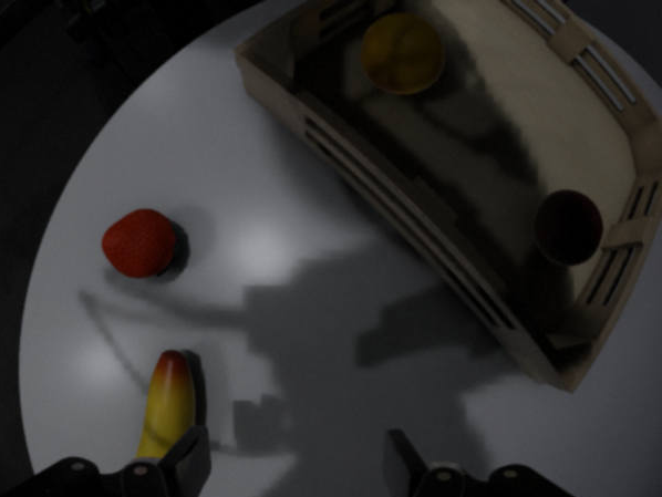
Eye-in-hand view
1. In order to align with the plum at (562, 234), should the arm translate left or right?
Right.
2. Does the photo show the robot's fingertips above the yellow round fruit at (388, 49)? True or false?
False.
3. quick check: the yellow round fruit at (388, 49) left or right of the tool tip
Right.
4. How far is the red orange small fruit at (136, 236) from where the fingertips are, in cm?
About 13.9 centimeters.
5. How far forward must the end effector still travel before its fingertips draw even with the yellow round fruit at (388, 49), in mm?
About 34 millimeters.
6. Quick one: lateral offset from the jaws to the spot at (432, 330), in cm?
8.7 centimeters right.
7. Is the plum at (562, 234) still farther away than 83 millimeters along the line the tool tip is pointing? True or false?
False.
